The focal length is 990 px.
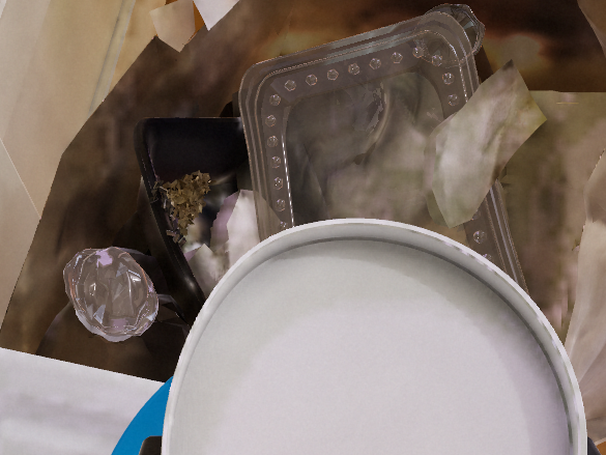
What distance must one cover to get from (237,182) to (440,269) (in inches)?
18.02

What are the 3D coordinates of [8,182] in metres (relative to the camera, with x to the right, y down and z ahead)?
(-0.188, -0.028, 0.631)

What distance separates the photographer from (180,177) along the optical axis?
22.44 inches

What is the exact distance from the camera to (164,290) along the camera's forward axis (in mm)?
534

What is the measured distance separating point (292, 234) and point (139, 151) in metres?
0.378

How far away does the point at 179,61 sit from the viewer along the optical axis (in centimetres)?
53.0

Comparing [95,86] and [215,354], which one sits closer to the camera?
[215,354]

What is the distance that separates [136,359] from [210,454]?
0.376 meters

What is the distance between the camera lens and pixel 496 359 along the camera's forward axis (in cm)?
14.0

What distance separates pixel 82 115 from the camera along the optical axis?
1.229 metres

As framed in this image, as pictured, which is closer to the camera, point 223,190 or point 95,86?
point 223,190

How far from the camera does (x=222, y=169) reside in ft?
1.935

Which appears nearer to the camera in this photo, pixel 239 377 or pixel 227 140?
pixel 239 377

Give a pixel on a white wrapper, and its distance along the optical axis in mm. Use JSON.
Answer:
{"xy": [485, 136], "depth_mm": 524}

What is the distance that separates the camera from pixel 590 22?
1.809ft

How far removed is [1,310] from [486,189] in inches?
13.22

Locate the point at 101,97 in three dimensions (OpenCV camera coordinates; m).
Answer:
(-0.260, -0.166, 1.272)

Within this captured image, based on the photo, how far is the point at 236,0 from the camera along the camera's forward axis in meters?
0.489
